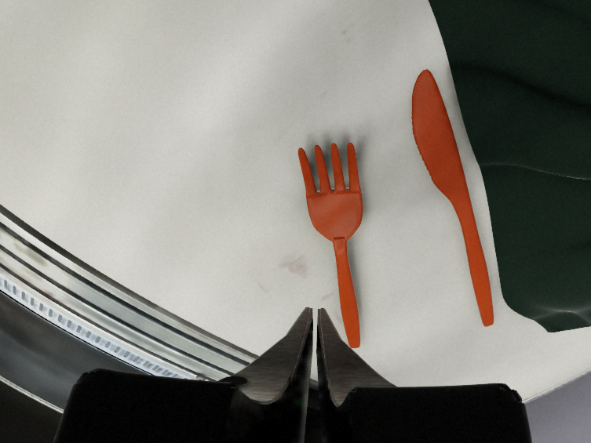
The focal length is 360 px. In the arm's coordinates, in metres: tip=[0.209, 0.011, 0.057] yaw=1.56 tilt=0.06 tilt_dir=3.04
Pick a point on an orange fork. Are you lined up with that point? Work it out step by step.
Orange fork: at (325, 205)
Going straight down, the gripper lands at: (318, 220)
Gap right in the image ~ 0.003 m
Gap up in the image ~ 0.008 m
Image right, in the arm's axes = (cos(yaw), sin(yaw)) = (cos(1.56), sin(1.56)) = (0.011, 1.000)
Image up, in the arm's axes = (-sin(yaw), cos(yaw)) = (-1.000, 0.011)
Move = gap right * image right + gap up * image up = 0.003 * (0.011, 1.000) + 0.008 * (-1.000, 0.011) = (-0.008, 0.003) m
Target = tip + move = (0.209, 0.011) + (-0.008, 0.003) = (0.201, 0.014) m
Length of the move = sqrt((-0.008)**2 + 0.003**2) = 0.009 m
Lined up (within 0.02 m)? 0.009 < 0.02, so yes
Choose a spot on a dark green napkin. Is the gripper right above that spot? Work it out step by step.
Dark green napkin: at (522, 1)
Going straight down, the gripper lands at: (318, 220)
Gap right in the image ~ 0.078 m
Gap up in the image ~ 0.115 m
Image right, in the arm's axes = (cos(yaw), sin(yaw)) = (cos(1.56), sin(1.56)) = (0.011, 1.000)
Image up, in the arm's axes = (-sin(yaw), cos(yaw)) = (-1.000, 0.011)
Move = gap right * image right + gap up * image up = 0.078 * (0.011, 1.000) + 0.115 * (-1.000, 0.011) = (-0.114, 0.079) m
Target = tip + move = (0.209, 0.011) + (-0.114, 0.079) = (0.095, 0.090) m
Length of the move = sqrt((-0.114)**2 + 0.079**2) = 0.139 m
Lined up (within 0.02 m)? 0.139 >= 0.02, so no
